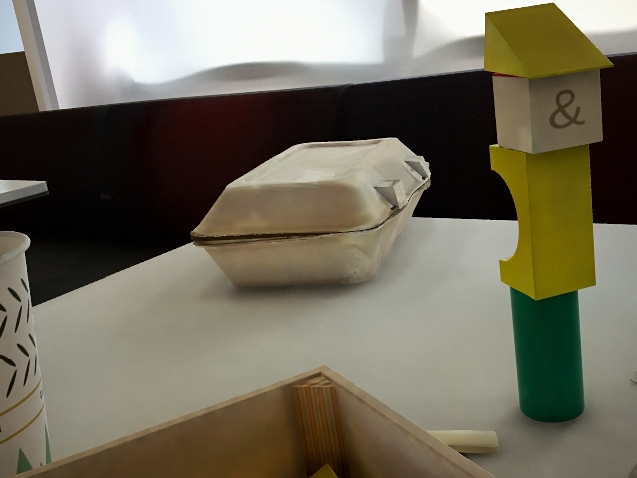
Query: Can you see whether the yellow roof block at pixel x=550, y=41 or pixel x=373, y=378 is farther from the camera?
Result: pixel x=373, y=378
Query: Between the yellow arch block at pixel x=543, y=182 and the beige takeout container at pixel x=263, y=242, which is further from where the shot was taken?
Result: the beige takeout container
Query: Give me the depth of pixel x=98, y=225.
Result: 201.3 centimeters
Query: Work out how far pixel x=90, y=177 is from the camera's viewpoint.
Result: 200.5 centimeters
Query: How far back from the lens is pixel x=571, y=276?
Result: 31.1 centimeters
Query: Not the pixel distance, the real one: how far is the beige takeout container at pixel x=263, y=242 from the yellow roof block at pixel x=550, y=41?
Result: 29.6 centimeters
